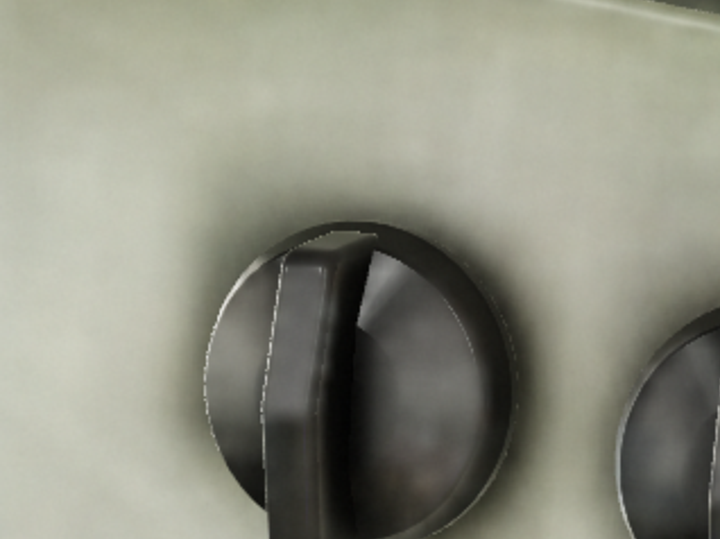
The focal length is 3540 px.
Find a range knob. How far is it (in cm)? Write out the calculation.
Location: (349, 415)
Edges: (287, 237), (434, 532)
Apparent size = √((434 − 287)² + (532 − 237)²) = 330 px
Physical size ≈ 5.3 cm
Depth = focal length × physical size / apparent size = 3540 × 5.3 / 330 = 56.9 cm
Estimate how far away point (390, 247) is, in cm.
56.0
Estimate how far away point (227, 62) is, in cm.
58.0
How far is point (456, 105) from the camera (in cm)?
56.8
